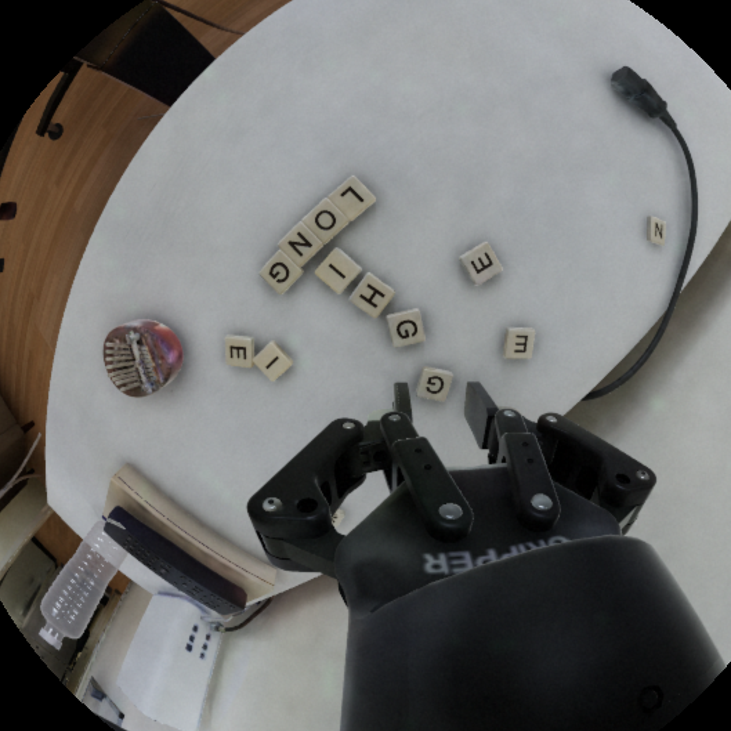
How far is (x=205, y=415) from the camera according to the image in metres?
0.205

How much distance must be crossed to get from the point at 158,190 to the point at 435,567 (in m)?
0.242

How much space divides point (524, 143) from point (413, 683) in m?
0.222

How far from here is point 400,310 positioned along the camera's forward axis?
173mm

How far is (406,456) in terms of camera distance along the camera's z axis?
90 millimetres

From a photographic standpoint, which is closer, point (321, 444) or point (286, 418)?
point (321, 444)

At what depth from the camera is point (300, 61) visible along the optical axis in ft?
0.393

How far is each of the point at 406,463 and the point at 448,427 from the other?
12.0 cm

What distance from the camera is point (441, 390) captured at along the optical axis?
18.3 cm

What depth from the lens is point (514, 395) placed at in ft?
0.618

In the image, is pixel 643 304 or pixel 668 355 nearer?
pixel 643 304

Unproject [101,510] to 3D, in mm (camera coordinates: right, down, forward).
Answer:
(-356, 185, 271)

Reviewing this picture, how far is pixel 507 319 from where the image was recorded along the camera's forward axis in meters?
0.171

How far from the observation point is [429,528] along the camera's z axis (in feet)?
0.218

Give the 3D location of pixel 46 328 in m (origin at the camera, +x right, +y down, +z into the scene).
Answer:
(-1.442, -0.183, 0.848)

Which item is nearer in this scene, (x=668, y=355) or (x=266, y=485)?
(x=266, y=485)

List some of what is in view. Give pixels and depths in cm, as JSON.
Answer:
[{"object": "brown kalimba", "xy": [147, 355], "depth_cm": 16.4}, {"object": "book", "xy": [165, 510], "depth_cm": 22.7}]

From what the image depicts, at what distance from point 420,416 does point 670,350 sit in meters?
0.273
